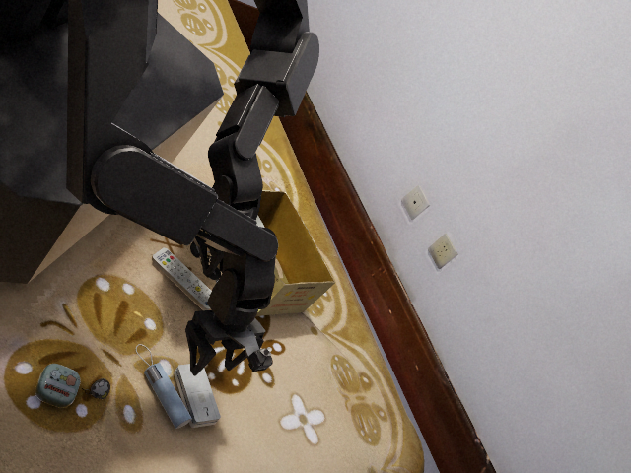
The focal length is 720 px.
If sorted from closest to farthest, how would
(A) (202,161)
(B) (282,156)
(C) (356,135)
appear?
1. (A) (202,161)
2. (B) (282,156)
3. (C) (356,135)

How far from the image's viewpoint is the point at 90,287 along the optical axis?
126.1cm

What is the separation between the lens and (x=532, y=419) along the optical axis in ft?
7.03

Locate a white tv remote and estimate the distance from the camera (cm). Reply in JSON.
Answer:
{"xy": [195, 288], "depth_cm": 136.9}

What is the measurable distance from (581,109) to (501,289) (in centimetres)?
59.0

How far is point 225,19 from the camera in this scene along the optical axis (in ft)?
6.92

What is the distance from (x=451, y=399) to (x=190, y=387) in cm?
132.2

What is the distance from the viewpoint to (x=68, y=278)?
1.24 meters

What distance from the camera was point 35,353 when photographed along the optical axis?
3.637 ft

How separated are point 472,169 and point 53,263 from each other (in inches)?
59.59

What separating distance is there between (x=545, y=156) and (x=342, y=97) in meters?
0.94

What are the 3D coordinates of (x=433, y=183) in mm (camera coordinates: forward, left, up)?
(2485, -407, 182)

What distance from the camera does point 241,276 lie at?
41.76 inches

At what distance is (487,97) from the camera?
2355 millimetres

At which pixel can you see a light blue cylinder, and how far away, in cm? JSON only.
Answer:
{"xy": [179, 413], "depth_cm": 117.6}

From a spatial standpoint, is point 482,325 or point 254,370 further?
point 482,325

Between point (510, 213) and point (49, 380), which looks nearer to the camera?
point (49, 380)

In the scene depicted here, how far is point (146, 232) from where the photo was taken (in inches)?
55.74

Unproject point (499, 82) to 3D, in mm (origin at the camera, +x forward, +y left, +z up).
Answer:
(2327, -594, 499)
